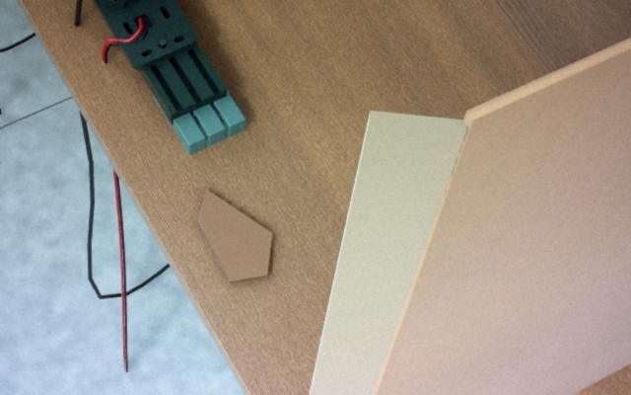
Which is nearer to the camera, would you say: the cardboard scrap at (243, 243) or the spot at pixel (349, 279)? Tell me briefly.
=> The closer one is the spot at pixel (349, 279).
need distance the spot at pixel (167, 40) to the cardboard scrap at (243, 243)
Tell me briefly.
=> About 8.5 inches, straight-line.
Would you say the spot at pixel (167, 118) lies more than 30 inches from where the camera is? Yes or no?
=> yes
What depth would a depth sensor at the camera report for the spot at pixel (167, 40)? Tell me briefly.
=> Estimated at 46.9 inches.
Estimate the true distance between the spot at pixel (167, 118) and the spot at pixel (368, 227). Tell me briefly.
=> About 26.7 inches apart.
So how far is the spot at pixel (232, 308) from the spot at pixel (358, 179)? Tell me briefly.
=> About 24.5 inches apart.
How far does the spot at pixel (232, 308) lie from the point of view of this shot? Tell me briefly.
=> The camera is 43.5 inches from the spot at pixel (232, 308).
